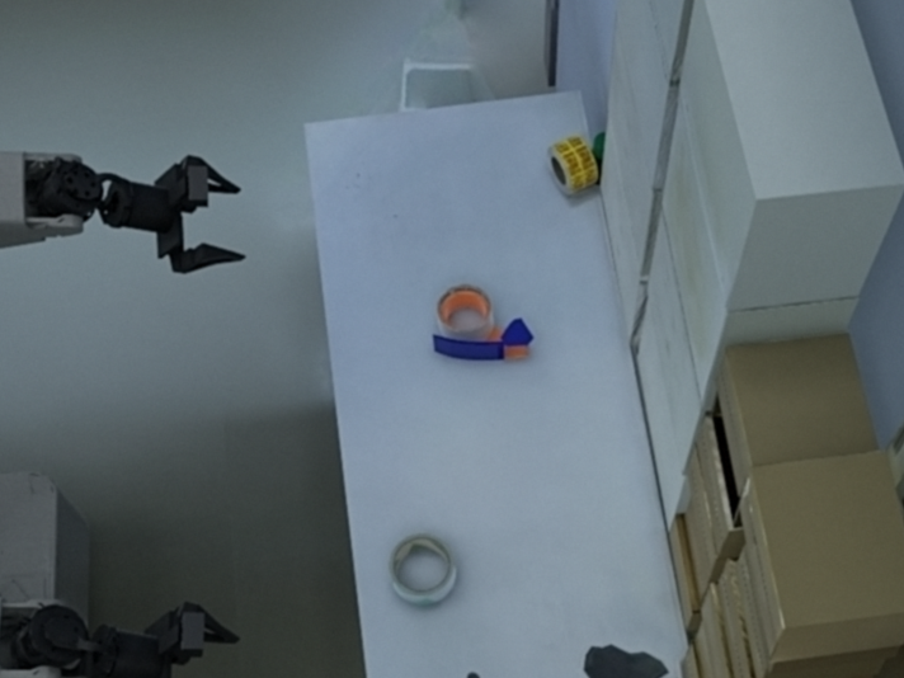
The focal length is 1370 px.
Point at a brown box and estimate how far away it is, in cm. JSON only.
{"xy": [813, 578], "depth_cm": 127.3}
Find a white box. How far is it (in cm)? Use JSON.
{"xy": [780, 136], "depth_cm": 125.0}
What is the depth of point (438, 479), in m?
2.008
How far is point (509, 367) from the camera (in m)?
2.072
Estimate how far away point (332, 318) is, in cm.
209.0
